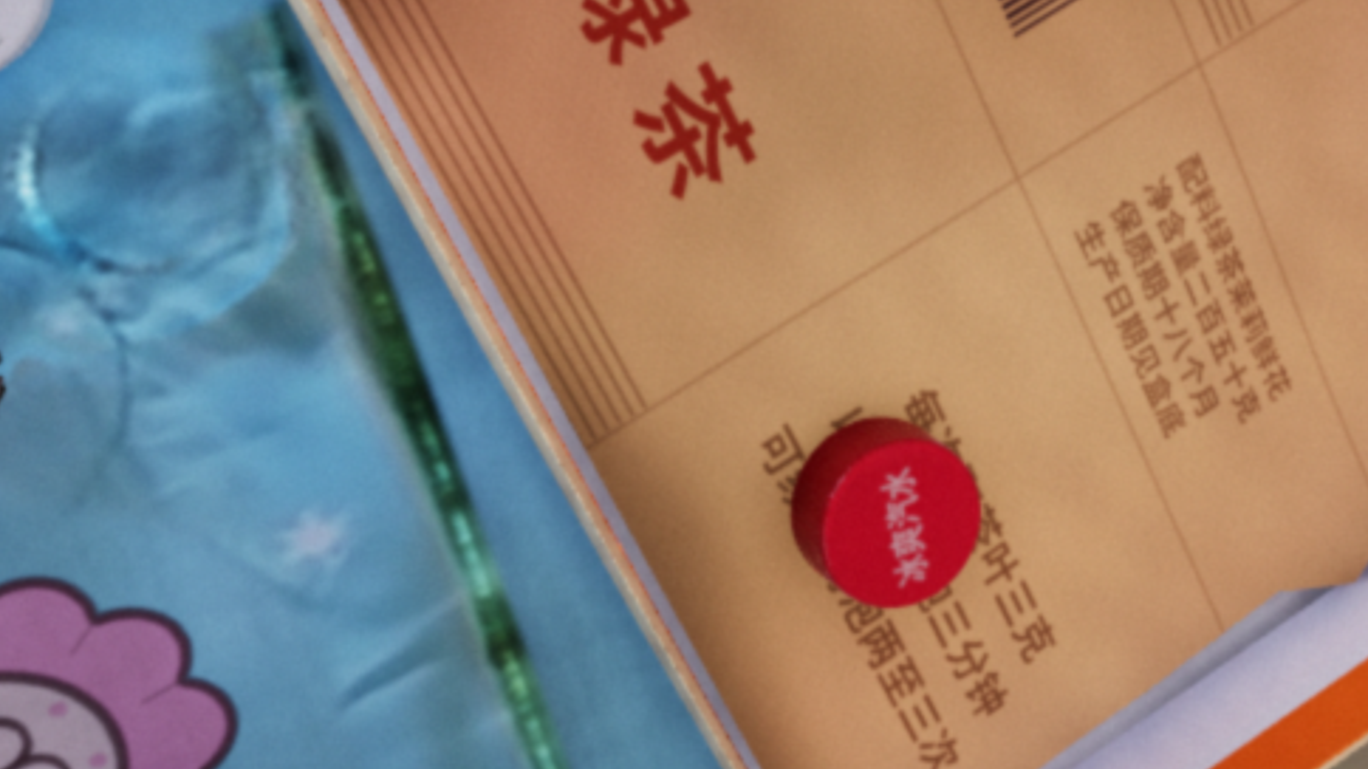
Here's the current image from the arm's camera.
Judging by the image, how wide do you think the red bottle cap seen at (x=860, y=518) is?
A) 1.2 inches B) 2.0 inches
A
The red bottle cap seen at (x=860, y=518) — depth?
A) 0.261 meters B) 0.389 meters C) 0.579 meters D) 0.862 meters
A
